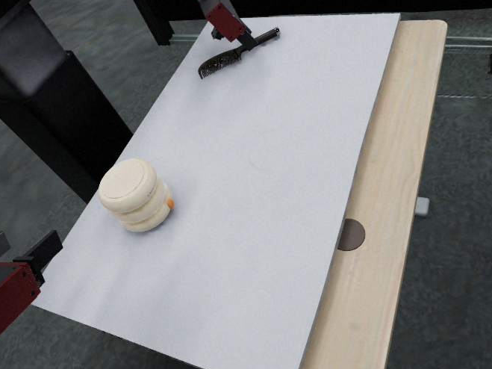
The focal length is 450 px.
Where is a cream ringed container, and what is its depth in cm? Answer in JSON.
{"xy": [135, 187], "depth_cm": 73.6}
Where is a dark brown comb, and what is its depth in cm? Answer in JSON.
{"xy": [235, 51], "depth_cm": 106.2}
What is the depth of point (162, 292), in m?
0.70
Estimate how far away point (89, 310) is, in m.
0.72
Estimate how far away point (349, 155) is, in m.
0.78
